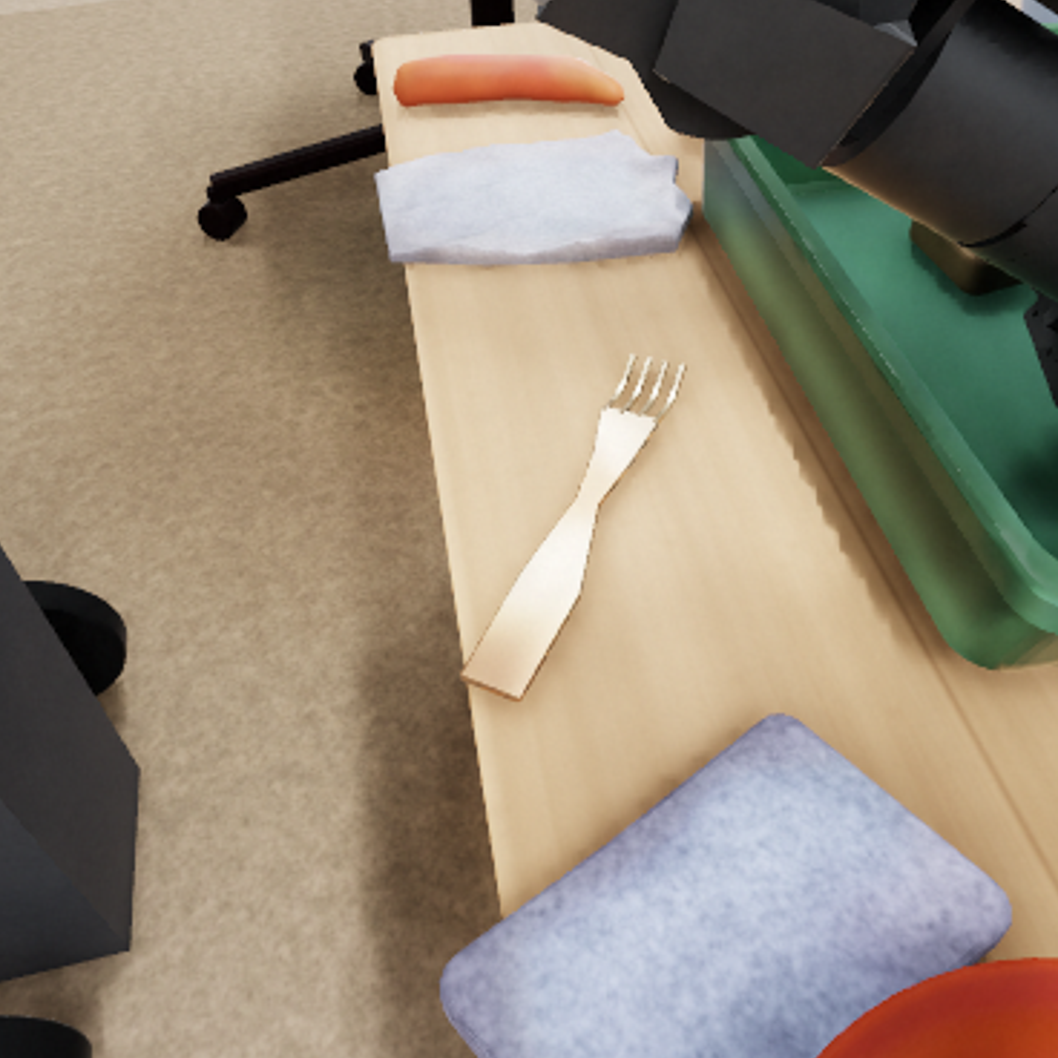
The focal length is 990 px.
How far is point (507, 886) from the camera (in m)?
0.260
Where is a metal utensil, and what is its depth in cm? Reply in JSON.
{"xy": [625, 435], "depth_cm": 37.3}
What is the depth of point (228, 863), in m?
0.727
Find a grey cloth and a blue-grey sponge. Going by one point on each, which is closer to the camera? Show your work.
Grey cloth: pixel (510, 225), depth ~ 48.1 cm
Blue-grey sponge: pixel (708, 930), depth ~ 23.2 cm
Compare the depths: 23.2 < 48.1
Answer: blue-grey sponge
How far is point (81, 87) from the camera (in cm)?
174.9
